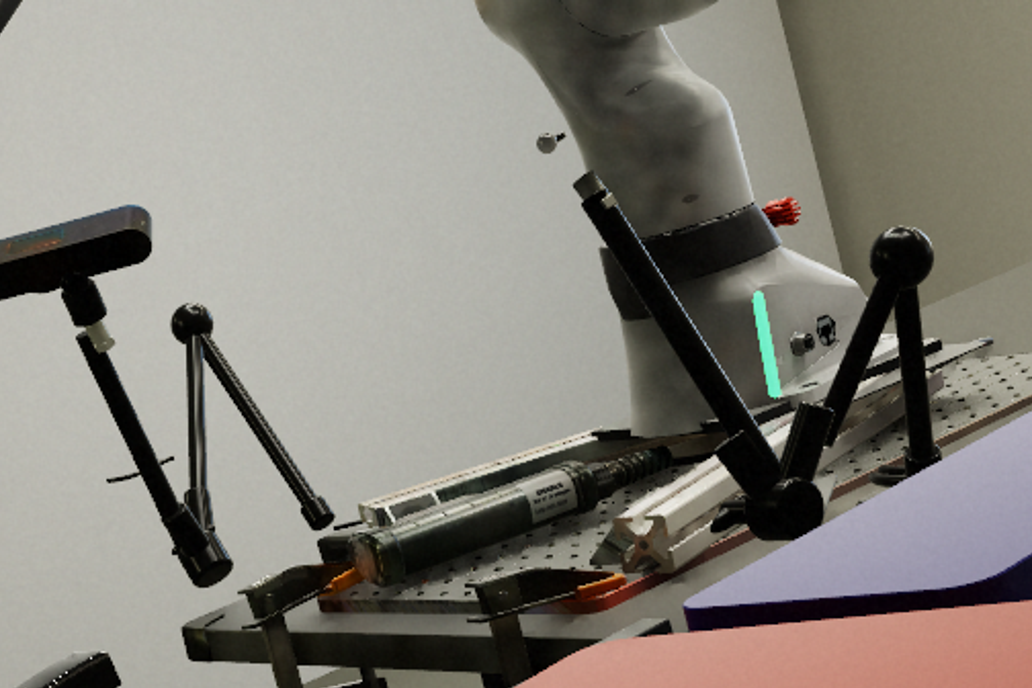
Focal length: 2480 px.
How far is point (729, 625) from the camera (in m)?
0.497
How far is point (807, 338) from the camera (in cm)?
176.0
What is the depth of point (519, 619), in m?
1.589
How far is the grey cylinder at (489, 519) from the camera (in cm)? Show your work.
Real size: about 25.4 cm
Edges: (354, 565), (673, 457)
Size in pixels = sqrt((673 - 354)^2 + (565 - 457)^2) = 337 px
Distance from the camera = focal length * real size / size in pixels = 2480 * 25.4 / 337 = 186.9 cm
